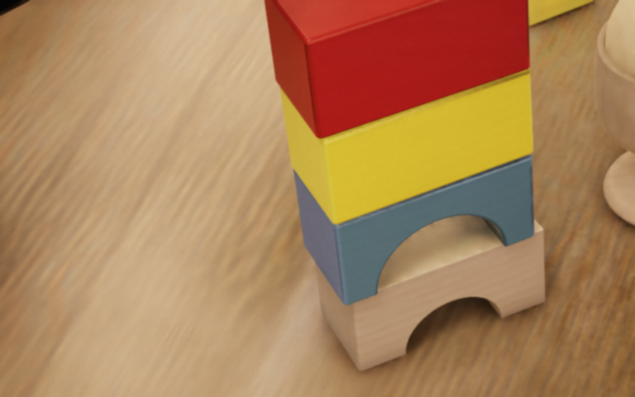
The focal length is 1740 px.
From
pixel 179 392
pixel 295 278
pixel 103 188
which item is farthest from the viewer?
pixel 103 188

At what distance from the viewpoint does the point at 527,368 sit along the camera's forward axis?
49.7 cm

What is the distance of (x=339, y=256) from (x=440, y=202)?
0.102 feet

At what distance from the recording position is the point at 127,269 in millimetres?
547

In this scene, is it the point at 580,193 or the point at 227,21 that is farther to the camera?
the point at 227,21

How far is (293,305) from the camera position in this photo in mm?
527

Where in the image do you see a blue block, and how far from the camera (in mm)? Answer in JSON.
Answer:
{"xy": [354, 240], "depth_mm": 467}

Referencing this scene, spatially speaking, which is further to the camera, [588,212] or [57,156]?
[57,156]

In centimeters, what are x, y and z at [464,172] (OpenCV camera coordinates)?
(4.0, -0.7, 46.9)

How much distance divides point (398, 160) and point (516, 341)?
79 mm

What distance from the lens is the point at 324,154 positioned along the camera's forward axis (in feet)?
1.465

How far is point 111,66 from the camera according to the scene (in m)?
0.634

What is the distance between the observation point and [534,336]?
50.6 cm

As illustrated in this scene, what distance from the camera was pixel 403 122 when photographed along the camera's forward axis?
1.479 ft

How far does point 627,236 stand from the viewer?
0.536 metres

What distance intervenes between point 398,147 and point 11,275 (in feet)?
0.513

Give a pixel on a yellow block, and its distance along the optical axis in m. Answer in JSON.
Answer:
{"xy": [482, 120], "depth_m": 0.462}

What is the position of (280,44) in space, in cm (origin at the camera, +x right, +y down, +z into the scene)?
(-0.9, -4.0, 44.7)

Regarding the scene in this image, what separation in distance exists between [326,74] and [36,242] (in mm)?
166
